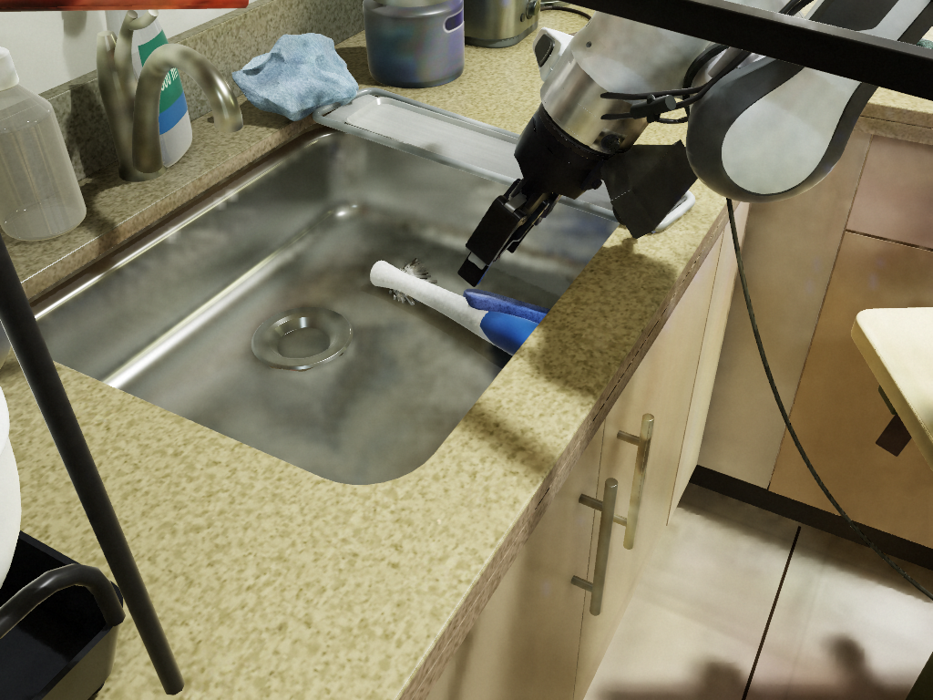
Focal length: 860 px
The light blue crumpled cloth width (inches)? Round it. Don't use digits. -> Three inches.
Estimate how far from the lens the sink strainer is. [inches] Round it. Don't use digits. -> Thirty-eight inches.
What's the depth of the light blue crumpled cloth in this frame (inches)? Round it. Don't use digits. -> Forty-one inches.
